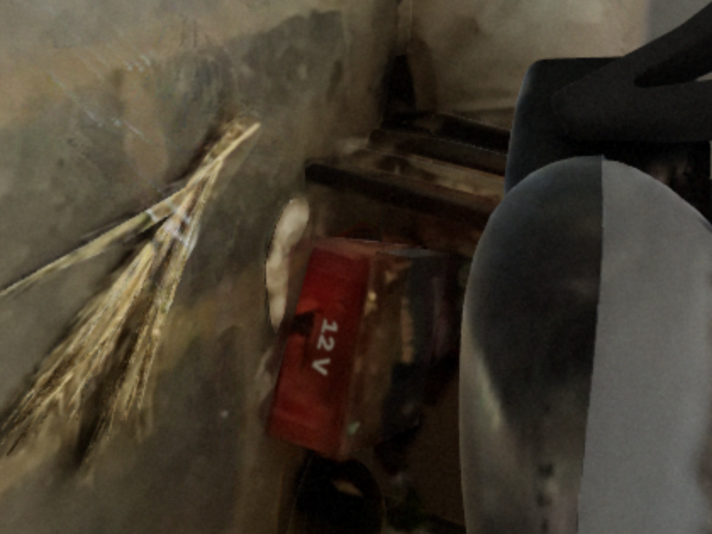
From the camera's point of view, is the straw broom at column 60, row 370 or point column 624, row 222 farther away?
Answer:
Probably the straw broom at column 60, row 370.
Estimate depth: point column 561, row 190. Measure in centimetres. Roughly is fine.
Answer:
13 cm from the camera.
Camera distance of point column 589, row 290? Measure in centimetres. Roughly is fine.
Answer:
The depth is 11 cm.
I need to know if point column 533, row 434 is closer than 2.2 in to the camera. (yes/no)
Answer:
no
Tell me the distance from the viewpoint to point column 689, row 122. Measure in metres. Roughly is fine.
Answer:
Roughly 0.16 m from the viewpoint.
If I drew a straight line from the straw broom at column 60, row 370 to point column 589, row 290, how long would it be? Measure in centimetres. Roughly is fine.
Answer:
My estimate is 197 cm.
